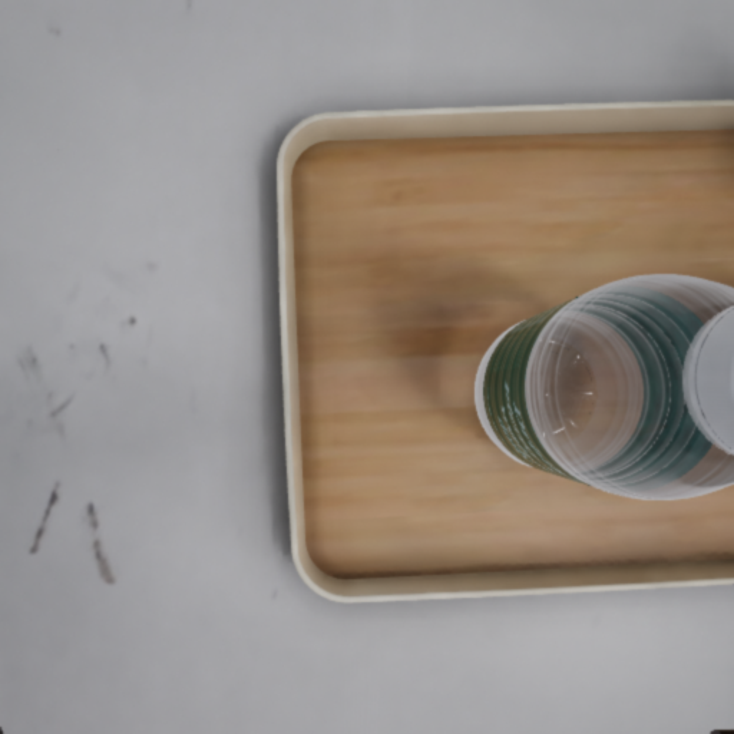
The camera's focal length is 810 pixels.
**Do you know how far the fingertips are from the spot at [349, 129]? (Unit: inches)**
9.9

**In the wrist cam view, is the spot at [22, 693] up or down from where the gripper points, and by how much? (Unit: inches) Use signs: + is up.**
-7.1

**Compute the lateral displacement of the spot at [22, 693] from the center of the fingertips. (Unit: inches) Positive means left.**
+5.3

**How far left or right should I steer the arm to line up with the spot at [486, 115]? (Unit: inches) Use signs: + is left.**
-1.9

**Please tell me if, in the camera image, the end effector must shift up or down to be aimed at the spot at [486, 115].**
up

**With 23 inches more along my pointing direction, would I still be short of the spot at [486, 115]?**
No.

